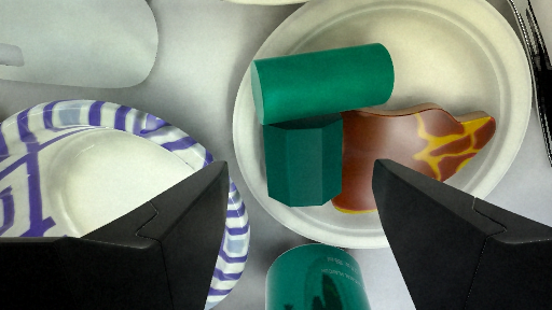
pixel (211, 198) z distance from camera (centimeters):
8.7
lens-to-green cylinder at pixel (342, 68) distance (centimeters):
14.8
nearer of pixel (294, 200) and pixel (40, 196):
pixel (294, 200)
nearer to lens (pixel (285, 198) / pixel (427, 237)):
pixel (427, 237)
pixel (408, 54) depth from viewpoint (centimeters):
17.6
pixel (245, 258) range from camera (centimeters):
19.1
